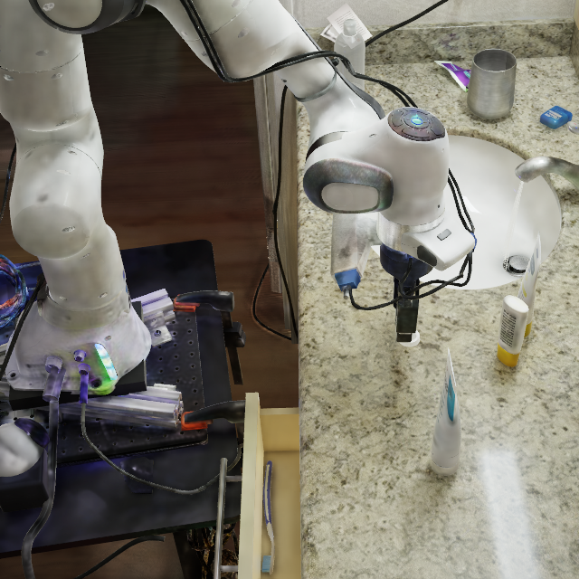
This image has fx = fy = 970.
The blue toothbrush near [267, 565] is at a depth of 1.34 m.
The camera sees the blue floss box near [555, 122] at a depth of 1.76 m.
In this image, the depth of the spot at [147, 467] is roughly 1.42 m.
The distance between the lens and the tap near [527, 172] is 1.59 m.
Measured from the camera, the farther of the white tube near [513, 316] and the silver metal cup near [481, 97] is the silver metal cup.
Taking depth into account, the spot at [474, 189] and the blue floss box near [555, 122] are 0.19 m apart.
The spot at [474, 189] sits 1.84 m from the camera.
